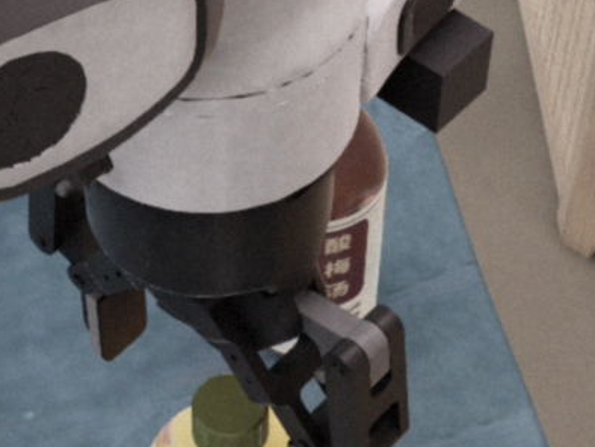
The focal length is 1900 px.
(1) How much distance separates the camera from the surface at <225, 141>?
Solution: 49.6 centimetres.
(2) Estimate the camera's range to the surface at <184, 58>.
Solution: 43.4 centimetres.
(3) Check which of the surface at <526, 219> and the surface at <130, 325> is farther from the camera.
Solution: The surface at <526, 219>.
